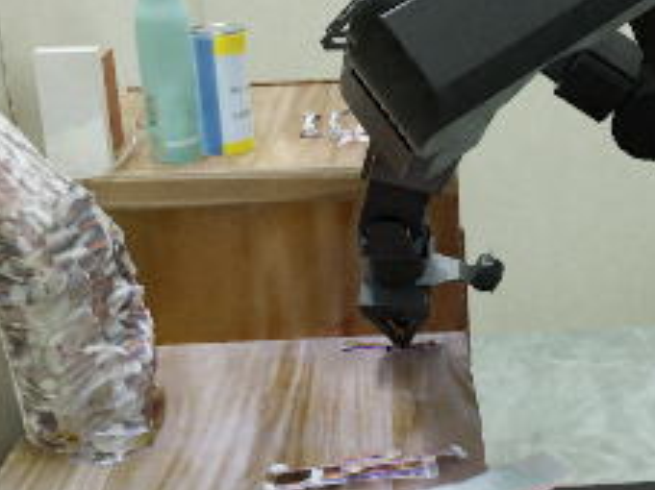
What's the length of the vector from the white box near (73, 122) to the teal bottle near (174, 99)? -> 0.10m
Could you check if the teal bottle near (174, 99) is closer to the camera than 3m? (yes/no) -> yes
What's the spatial distance between point (367, 433) and point (633, 174)? -> 1.73m
